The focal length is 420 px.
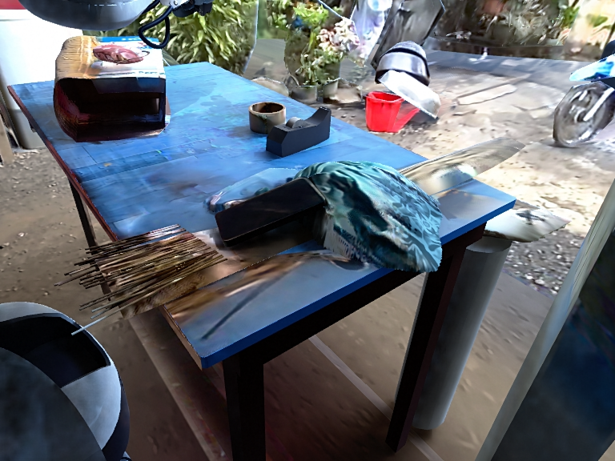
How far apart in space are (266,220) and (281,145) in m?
0.294

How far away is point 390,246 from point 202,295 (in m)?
0.251

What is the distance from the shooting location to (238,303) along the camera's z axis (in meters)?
0.494

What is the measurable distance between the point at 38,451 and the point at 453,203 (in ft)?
2.352

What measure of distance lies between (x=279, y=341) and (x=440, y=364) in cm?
68.4

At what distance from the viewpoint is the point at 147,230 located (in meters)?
0.613

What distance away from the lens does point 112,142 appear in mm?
872

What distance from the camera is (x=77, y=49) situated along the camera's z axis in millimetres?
974

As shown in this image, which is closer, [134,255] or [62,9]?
[62,9]

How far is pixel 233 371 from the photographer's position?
1.782 ft

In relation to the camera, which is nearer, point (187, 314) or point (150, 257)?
point (187, 314)

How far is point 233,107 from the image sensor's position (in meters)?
1.094

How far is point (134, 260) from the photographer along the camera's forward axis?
522 mm

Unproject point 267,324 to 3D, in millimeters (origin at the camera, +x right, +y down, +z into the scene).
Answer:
(-45, 105, 469)

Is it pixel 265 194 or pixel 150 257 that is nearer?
pixel 150 257

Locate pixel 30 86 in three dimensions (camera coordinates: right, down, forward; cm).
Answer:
(-77.4, -40.1, 117.3)

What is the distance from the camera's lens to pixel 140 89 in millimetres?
870
